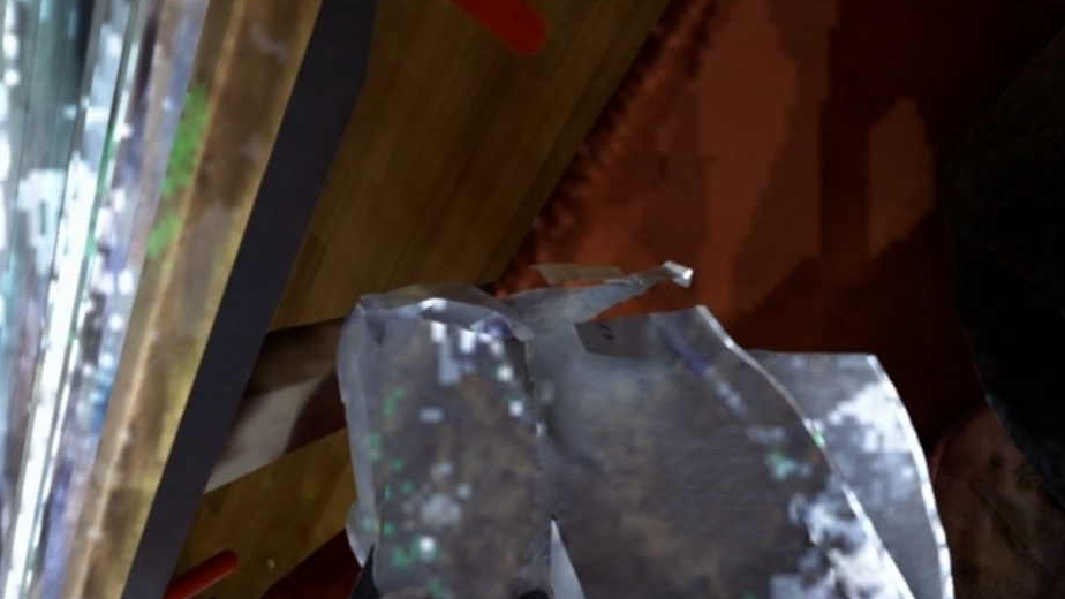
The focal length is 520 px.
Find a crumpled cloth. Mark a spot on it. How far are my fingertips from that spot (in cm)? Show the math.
Where the fingertips would meet: at (457, 566), depth: about 13.5 cm
Crumpled cloth: at (705, 495), depth: about 10.8 cm
Ahead = object depth - fingertip depth = 10.8 - 13.5 = -2.7 cm
Right of the fingertips: about 5.4 cm
Down from the fingertips: about -2.6 cm
Distance = sqrt(ahead^2 + right^2 + down^2) = sqrt((-2.7)^2 + 5.4^2 + (-2.6)^2) = 6.6 cm
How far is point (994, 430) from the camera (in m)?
0.248
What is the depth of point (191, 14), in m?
0.122
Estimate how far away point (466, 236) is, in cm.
95.6
